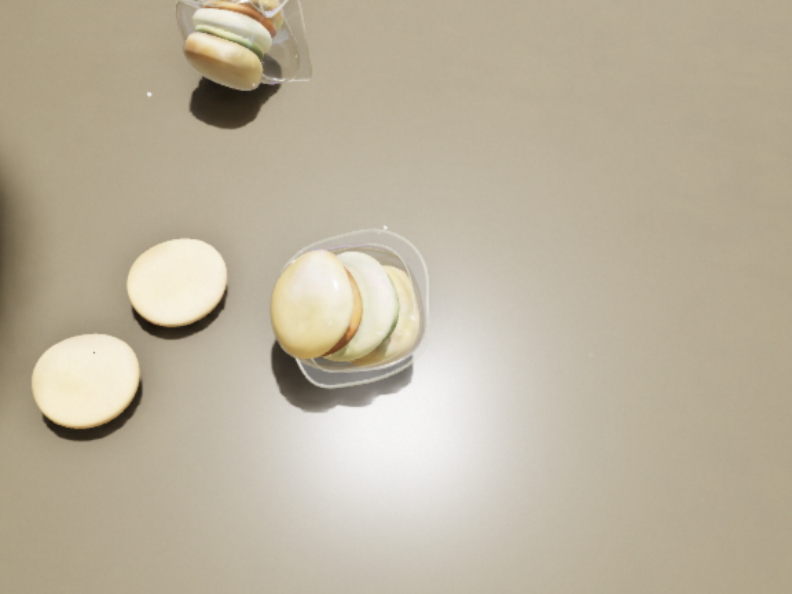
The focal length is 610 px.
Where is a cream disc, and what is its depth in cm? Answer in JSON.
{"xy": [59, 380], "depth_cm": 13.9}
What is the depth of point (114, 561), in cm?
12.8
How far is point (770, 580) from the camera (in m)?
0.127
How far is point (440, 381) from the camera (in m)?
0.147
